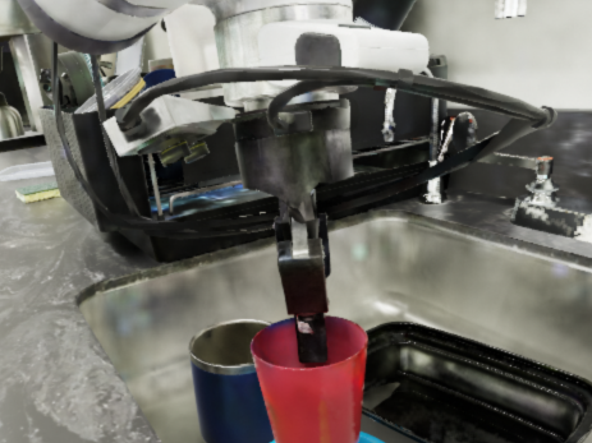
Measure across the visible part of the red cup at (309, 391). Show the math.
True span: about 6.5 cm
Edge pixels: (262, 391), (363, 391)
Span in pixels = 363 - 262 = 101 px
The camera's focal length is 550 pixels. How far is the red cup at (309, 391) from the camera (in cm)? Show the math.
Distance from the camera = focal length * true span / span in pixels = 550 * 6.5 / 101 = 35.4 cm
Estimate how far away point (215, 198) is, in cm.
77.4
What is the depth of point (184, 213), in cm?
71.1
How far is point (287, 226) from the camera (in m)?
0.345
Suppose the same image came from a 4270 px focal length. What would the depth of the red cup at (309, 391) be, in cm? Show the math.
Distance from the camera = focal length * true span / span in pixels = 4270 * 6.5 / 101 = 274.8 cm
